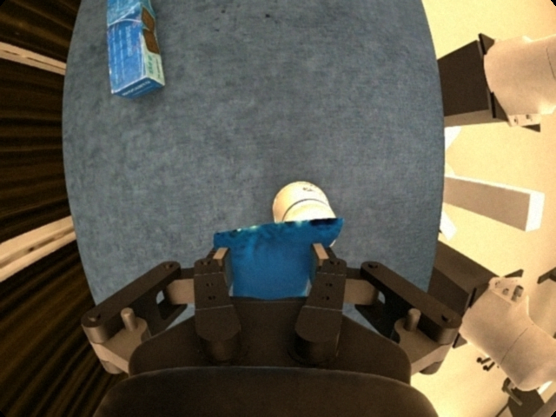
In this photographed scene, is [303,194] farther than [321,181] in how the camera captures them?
No

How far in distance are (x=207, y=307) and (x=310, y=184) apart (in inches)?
9.60

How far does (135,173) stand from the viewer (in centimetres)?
29.0

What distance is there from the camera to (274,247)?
139 millimetres

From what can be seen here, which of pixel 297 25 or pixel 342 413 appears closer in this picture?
pixel 342 413

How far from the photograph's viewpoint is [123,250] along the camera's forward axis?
315 millimetres

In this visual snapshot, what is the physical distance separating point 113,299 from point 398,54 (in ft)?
1.30

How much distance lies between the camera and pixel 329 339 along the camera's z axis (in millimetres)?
51

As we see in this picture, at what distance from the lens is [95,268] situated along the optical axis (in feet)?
1.05

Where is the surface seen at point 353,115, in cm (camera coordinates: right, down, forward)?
(9.7, -12.1, 28.0)

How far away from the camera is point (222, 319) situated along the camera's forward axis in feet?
0.19

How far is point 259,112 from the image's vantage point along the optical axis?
27.8cm

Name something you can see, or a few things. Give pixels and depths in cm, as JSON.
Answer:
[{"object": "blue wrapped snack packet", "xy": [265, 248], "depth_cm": 13.9}, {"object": "blue cookie box", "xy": [135, 57], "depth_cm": 21.0}]

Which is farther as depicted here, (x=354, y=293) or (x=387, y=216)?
(x=387, y=216)

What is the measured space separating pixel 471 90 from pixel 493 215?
0.29 m

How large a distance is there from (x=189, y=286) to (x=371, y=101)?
299mm

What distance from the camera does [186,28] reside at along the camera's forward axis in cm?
24.7

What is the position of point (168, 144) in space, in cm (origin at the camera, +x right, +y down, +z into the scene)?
(-14.6, -8.5, 28.3)
